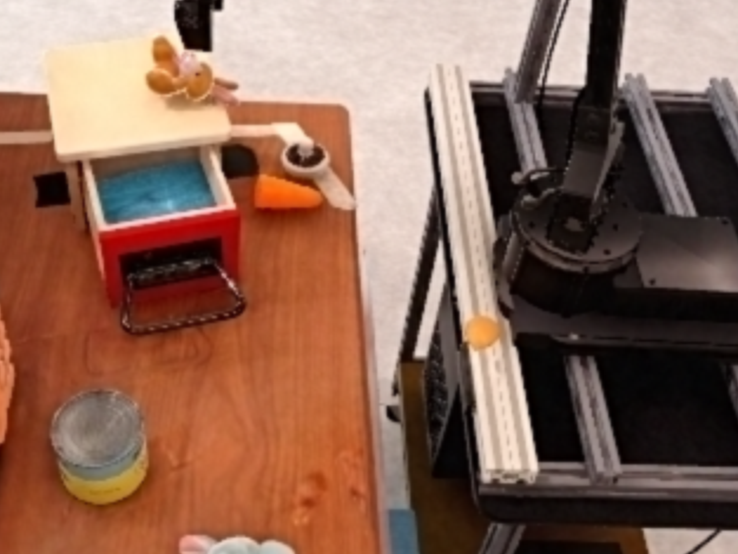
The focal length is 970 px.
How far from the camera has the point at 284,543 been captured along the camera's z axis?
0.696 m

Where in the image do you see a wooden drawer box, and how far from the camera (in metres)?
(93, 121), 0.820 metres

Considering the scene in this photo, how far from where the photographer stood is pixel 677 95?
1091mm

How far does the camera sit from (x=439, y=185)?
0.979 metres

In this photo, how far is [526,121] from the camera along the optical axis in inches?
39.67

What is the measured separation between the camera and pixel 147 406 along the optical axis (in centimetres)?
75.8

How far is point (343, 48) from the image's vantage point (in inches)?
86.65

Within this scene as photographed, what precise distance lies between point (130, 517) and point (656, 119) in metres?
0.664

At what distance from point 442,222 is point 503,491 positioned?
292mm

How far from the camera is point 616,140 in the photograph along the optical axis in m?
0.746

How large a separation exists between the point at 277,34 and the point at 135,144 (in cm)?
147.6

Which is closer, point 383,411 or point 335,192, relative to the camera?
point 335,192

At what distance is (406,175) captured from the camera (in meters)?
1.937

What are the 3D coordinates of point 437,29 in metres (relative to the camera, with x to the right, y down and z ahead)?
(0.161, -0.585, 2.286)

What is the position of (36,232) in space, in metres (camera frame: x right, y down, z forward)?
(-0.302, -0.041, 0.867)

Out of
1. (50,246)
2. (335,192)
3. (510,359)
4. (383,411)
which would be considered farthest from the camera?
(383,411)

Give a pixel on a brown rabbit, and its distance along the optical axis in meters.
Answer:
[173, 76], 0.834 meters

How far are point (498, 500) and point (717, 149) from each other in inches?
20.28

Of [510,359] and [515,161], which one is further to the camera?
[515,161]

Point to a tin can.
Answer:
(95, 453)
